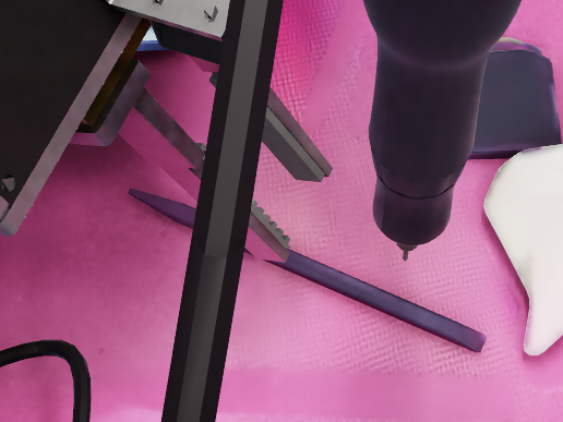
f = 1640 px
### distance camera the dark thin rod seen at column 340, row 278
I'd say 575 mm.

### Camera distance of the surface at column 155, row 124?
473 mm from the camera.

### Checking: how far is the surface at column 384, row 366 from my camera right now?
That's 566 mm.

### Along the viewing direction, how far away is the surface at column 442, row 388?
563 mm from the camera.

